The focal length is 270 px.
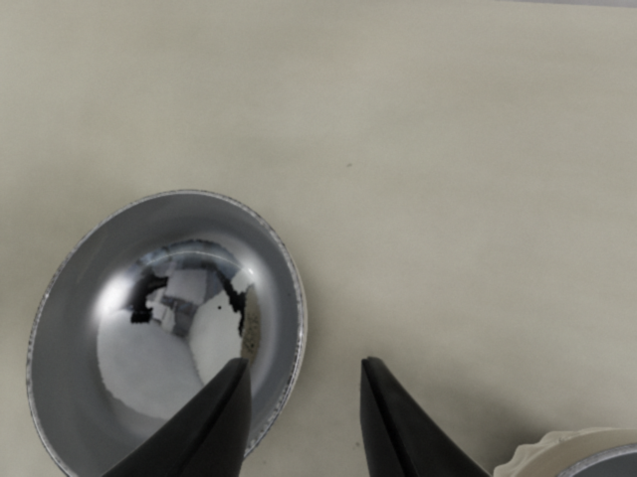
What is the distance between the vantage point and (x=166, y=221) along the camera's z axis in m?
0.17

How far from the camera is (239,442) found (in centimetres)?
7.5

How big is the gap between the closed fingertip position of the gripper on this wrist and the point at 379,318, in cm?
9.8

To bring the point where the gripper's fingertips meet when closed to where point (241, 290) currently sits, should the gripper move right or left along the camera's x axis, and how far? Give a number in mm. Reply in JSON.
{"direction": "left", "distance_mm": 48}

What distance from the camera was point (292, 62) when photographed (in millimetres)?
252

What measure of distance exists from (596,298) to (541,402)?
0.232 ft

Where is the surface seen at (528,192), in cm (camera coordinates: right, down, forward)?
(14.4, -3.2, 18.5)

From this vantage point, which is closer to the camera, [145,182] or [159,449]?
[159,449]

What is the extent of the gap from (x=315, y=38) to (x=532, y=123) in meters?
0.20

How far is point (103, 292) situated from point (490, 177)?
0.27 m

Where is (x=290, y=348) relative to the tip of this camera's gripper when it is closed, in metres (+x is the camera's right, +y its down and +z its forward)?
(-0.011, 0.013, 0.059)

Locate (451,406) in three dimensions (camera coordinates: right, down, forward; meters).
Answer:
(0.077, 0.098, 0.156)

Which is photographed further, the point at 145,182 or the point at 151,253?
the point at 145,182

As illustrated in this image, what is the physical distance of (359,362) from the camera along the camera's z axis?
0.555ft

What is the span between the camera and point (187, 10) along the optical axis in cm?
29.6

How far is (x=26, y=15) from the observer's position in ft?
1.11

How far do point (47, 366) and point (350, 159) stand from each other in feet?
0.72

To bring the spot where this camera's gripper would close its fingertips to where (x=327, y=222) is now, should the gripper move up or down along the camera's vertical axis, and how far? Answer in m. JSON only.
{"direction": "up", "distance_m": 0.059}

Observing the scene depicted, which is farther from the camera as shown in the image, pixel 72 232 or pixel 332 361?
pixel 72 232

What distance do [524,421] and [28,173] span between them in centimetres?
44.0

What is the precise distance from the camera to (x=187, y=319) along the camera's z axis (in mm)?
181

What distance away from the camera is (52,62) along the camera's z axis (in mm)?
304

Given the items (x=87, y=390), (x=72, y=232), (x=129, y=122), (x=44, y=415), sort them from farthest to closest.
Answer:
1. (x=129, y=122)
2. (x=72, y=232)
3. (x=87, y=390)
4. (x=44, y=415)

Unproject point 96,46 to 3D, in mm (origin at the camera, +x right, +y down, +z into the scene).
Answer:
(-249, -216, 301)

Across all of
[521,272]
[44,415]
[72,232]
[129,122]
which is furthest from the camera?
[129,122]

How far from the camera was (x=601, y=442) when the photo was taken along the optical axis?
0.307ft

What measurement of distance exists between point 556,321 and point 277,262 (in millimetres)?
171
